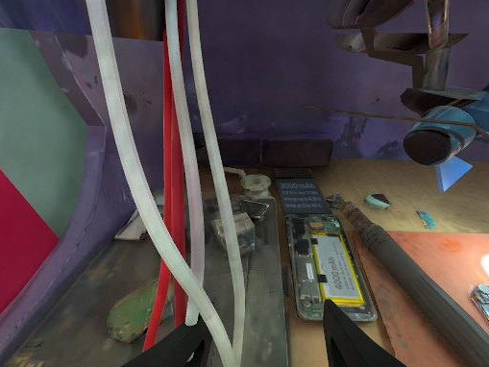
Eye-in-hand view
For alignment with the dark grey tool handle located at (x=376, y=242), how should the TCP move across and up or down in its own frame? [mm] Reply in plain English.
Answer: It's 120 millimeters right and 43 millimeters down.
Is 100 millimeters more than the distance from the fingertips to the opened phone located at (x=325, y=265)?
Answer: no
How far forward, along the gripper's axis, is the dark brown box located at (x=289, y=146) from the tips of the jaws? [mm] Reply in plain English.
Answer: Estimated 354 millimeters.
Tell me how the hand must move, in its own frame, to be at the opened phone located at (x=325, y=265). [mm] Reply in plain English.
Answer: You'd move 59 millimeters right, 67 millimeters down and 136 millimeters forward.
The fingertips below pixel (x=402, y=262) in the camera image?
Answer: Yes.
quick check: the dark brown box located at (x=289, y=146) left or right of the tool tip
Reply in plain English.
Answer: I'd say right.
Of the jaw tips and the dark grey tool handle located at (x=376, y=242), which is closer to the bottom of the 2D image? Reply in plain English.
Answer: The jaw tips are closer to the bottom edge than the dark grey tool handle located at (x=376, y=242).
